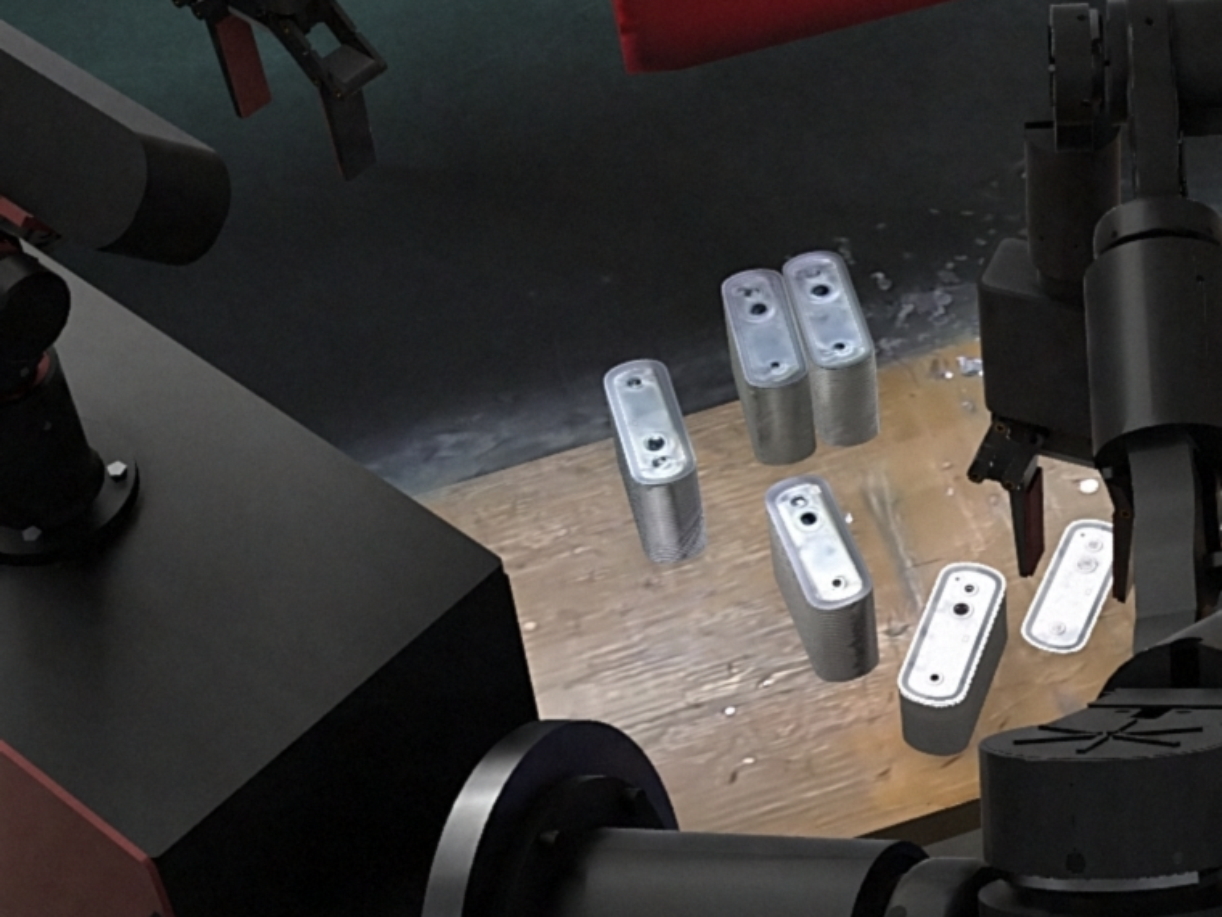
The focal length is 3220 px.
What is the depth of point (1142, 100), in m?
1.491
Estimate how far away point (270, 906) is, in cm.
112.1
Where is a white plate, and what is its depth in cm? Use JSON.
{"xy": [1068, 599], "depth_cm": 180.6}
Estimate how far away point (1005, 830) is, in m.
1.020
